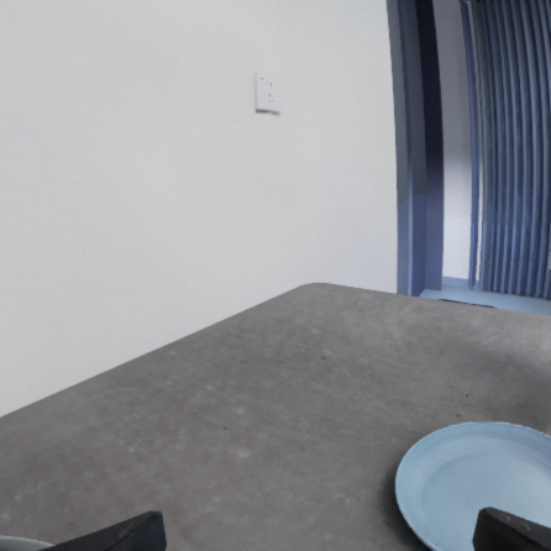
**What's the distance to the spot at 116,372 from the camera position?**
608 millimetres

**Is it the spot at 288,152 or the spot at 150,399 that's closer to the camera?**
The spot at 150,399

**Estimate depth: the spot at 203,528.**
299 millimetres

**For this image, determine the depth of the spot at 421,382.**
509 millimetres

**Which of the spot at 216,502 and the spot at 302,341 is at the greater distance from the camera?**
The spot at 302,341

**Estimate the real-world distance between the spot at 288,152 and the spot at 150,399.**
672 millimetres

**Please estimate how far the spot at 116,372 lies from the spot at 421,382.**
493 millimetres

